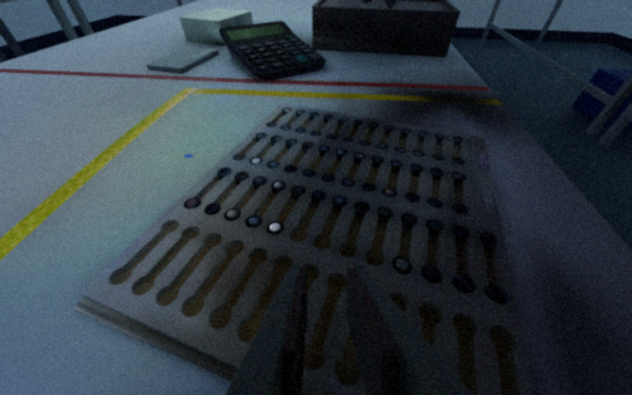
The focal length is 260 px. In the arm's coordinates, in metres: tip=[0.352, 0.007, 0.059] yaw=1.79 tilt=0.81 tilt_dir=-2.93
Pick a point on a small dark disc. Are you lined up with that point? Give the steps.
Small dark disc: at (503, 298)
Where the gripper would land if lowered straight down: (324, 328)
Gap right in the image ≈ 0.090 m
Gap up in the image ≈ 0.012 m
Image right, in the arm's axes = (cos(yaw), sin(yaw)) = (cos(1.79), sin(1.79)) = (-0.217, 0.976)
Image up, in the arm's axes = (-sin(yaw), cos(yaw)) = (-0.976, -0.217)
Move = gap right × image right + gap up × image up = 0.090 × (-0.217, 0.976) + 0.012 × (-0.976, -0.217) = (-0.031, 0.085) m
Target = tip + move = (0.352, 0.007) + (-0.031, 0.085) = (0.321, 0.092) m
Length of the move = √((-0.031)² + 0.085²) = 0.090 m
Lined up (within 0.02 m)? 0.090 ≥ 0.02, so no
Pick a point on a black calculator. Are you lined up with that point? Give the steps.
Black calculator: at (261, 44)
Where the gripper would land if lowered straight down: (324, 328)
Gap right in the image ≈ -0.088 m
Gap up in the image ≈ 0.405 m
Image right, in the arm's axes = (cos(yaw), sin(yaw)) = (cos(1.79), sin(1.79)) = (-0.217, 0.976)
Image up, in the arm's axes = (-sin(yaw), cos(yaw)) = (-0.976, -0.217)
Move = gap right × image right + gap up × image up = -0.088 × (-0.217, 0.976) + 0.405 × (-0.976, -0.217) = (-0.376, -0.174) m
Target = tip + move = (0.352, 0.007) + (-0.376, -0.174) = (-0.024, -0.167) m
Length of the move = √((-0.376)² + (-0.174)²) = 0.414 m
Lined up (within 0.02 m)? 0.414 ≥ 0.02, so no
